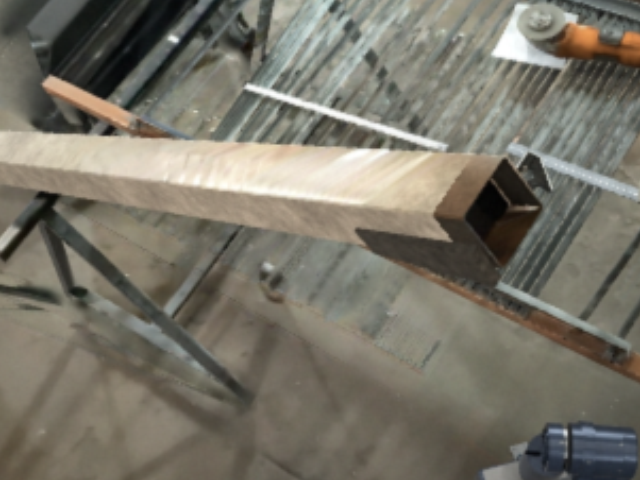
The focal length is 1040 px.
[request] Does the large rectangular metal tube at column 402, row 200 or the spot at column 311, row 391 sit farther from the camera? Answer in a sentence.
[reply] In terms of distance to the camera, between the large rectangular metal tube at column 402, row 200 and the spot at column 311, row 391 the larger belongs to the spot at column 311, row 391.
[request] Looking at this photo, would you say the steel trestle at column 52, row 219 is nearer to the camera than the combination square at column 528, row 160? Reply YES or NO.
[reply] NO
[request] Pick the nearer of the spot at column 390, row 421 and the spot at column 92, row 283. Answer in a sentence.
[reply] Between the spot at column 92, row 283 and the spot at column 390, row 421, the nearer to the camera turns out to be the spot at column 390, row 421.
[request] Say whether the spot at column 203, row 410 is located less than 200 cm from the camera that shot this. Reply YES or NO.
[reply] NO
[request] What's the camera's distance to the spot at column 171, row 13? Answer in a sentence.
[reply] The camera sees the spot at column 171, row 13 at a depth of 326 cm.
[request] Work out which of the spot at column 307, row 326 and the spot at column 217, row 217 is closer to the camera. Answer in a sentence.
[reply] From the camera's viewpoint, the closer of the spot at column 307, row 326 and the spot at column 217, row 217 is the spot at column 217, row 217.
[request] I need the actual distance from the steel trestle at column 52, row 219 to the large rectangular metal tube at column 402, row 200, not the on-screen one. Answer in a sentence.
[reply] In the real scene, the steel trestle at column 52, row 219 and the large rectangular metal tube at column 402, row 200 are separated by 134 cm, point to point.
